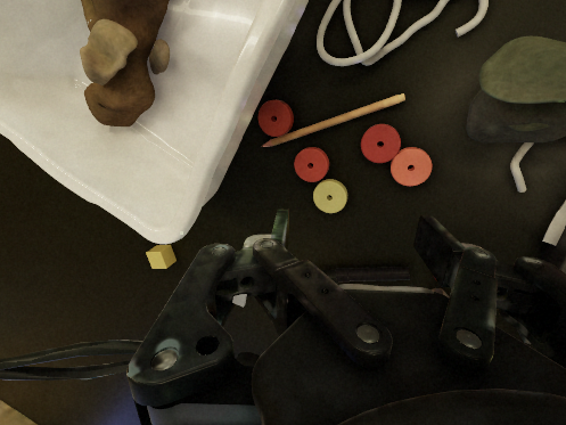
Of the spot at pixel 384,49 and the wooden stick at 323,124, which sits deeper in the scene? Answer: The wooden stick at 323,124
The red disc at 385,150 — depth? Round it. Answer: 26 centimetres
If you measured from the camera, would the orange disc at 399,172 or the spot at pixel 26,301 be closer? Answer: The orange disc at 399,172
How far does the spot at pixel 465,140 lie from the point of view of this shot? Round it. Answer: 24 centimetres
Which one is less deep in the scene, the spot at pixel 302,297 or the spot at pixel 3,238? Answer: The spot at pixel 302,297
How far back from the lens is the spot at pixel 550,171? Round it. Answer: 23 centimetres
